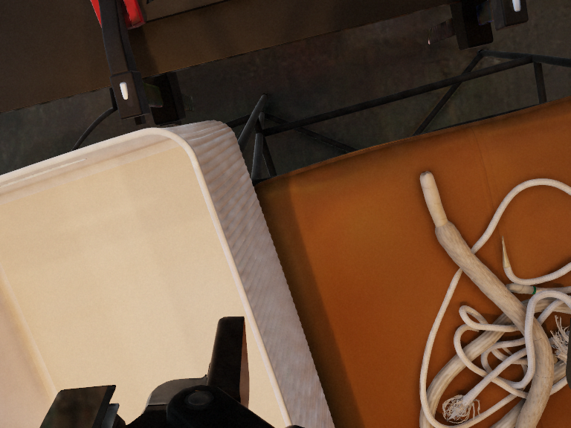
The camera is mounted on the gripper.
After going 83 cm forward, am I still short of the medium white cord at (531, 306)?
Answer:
Nope
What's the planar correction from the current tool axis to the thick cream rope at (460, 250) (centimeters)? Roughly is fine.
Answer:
The alignment correction needed for the thick cream rope at (460, 250) in the tool frame is 13 cm right and 10 cm down.
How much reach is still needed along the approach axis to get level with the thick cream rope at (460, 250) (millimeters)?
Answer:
Around 376 mm forward.
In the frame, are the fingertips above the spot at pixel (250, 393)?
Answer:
Yep.
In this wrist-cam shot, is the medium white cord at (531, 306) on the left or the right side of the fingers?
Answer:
For the medium white cord at (531, 306), it's right.
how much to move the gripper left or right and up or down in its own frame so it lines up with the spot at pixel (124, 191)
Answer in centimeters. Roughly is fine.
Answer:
The in-plane displacement from the gripper axis to the spot at pixel (124, 191) amounts to 17 cm left and 4 cm down.
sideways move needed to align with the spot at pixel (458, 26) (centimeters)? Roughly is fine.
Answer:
I'd say 11 cm right.
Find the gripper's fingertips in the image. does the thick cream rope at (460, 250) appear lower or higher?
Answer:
In the image, the thick cream rope at (460, 250) appears higher than the gripper's fingertips.
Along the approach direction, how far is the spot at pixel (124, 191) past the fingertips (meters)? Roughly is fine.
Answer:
Still 0.38 m.
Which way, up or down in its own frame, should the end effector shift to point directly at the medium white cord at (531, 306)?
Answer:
In the gripper's frame, pointing straight at the medium white cord at (531, 306) requires the gripper to move down.
